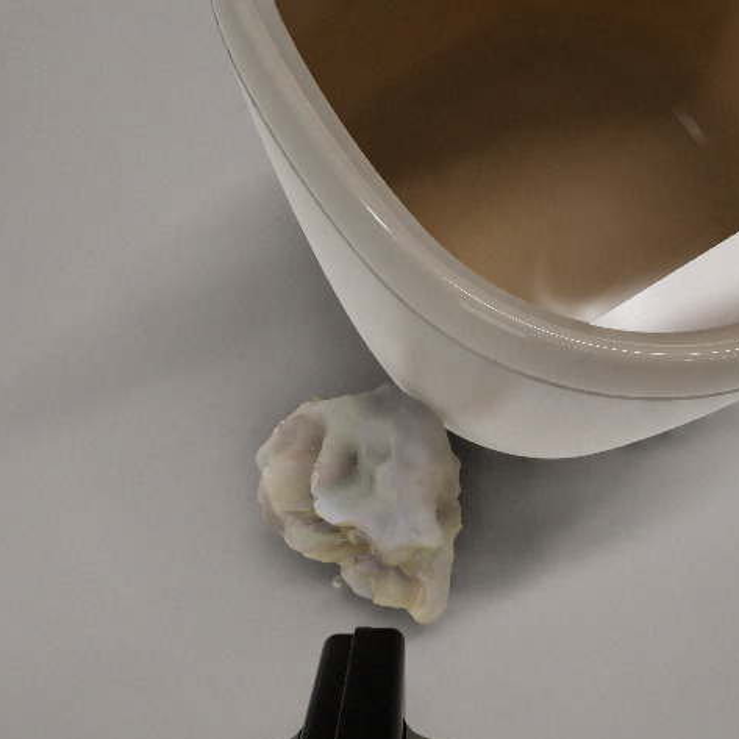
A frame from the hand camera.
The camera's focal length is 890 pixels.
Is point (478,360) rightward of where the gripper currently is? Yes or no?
Yes.
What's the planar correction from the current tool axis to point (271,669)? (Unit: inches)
left by 1.3, down by 2.1
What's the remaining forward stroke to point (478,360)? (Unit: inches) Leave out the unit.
0.6
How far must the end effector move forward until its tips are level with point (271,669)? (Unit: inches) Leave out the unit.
4.6
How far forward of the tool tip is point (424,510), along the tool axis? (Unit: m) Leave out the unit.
0.089
